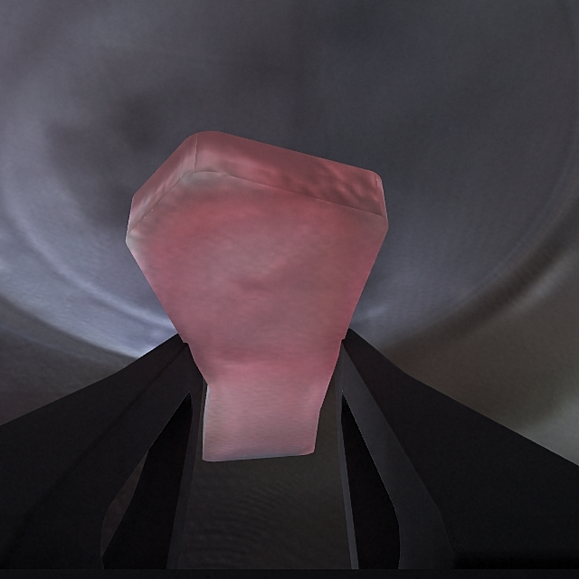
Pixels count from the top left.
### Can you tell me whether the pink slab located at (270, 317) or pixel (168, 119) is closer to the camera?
the pink slab located at (270, 317)

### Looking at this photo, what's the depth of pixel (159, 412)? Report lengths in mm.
about 91 millimetres

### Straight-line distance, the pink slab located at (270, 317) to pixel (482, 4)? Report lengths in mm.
about 76 millimetres

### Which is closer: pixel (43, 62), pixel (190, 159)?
pixel (190, 159)

